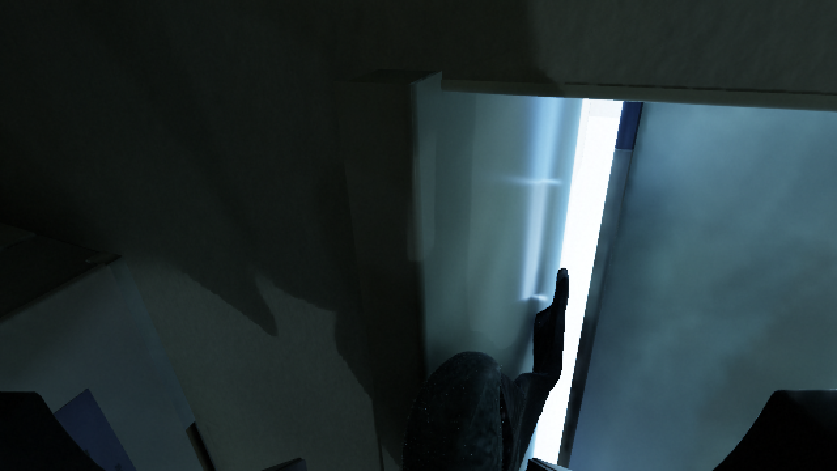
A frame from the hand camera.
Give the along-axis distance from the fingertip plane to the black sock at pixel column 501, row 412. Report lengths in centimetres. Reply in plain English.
Around 0.7 centimetres forward.
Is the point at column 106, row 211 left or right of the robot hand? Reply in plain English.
Left, I think.
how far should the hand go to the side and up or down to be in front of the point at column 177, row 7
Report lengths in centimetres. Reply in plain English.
I'd say 7.1 centimetres left and 13.9 centimetres up.
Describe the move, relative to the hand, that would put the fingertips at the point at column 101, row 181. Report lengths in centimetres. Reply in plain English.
13.7 centimetres left, 7.6 centimetres up and 8.0 centimetres forward to get there.
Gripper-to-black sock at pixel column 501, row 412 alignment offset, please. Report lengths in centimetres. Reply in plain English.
Move 2.8 centimetres right and 1.8 centimetres up to align with the black sock at pixel column 501, row 412.
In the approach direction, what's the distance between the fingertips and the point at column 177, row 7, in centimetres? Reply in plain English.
Approx. 4.0 centimetres.
